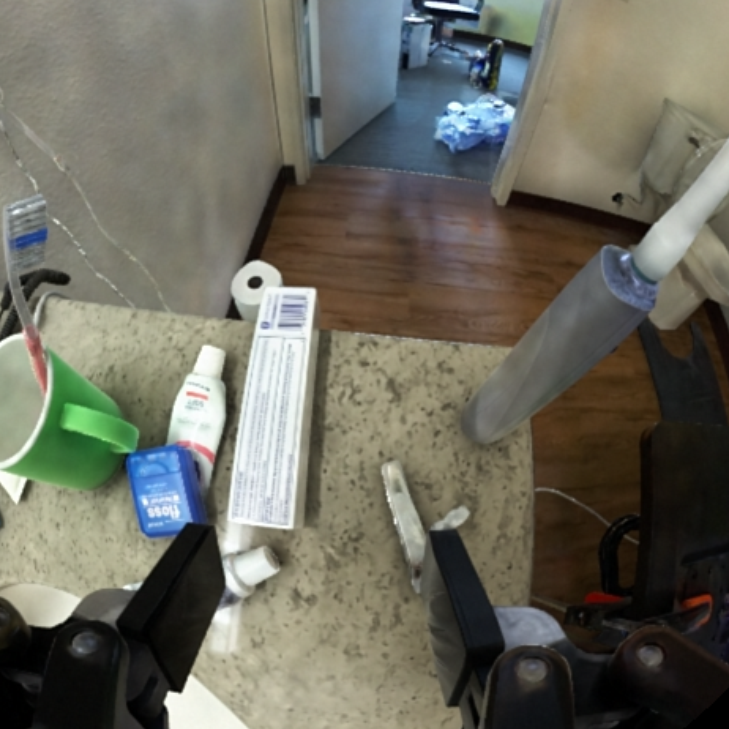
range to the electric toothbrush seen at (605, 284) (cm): 9
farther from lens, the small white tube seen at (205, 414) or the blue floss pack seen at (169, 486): small white tube
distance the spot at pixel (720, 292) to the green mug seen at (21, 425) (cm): 174
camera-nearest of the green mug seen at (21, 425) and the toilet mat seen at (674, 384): green mug
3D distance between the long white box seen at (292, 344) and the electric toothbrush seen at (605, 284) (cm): 16
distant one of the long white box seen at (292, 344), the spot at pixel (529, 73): spot at pixel (529, 73)
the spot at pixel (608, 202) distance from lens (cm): 140
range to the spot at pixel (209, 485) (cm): 20
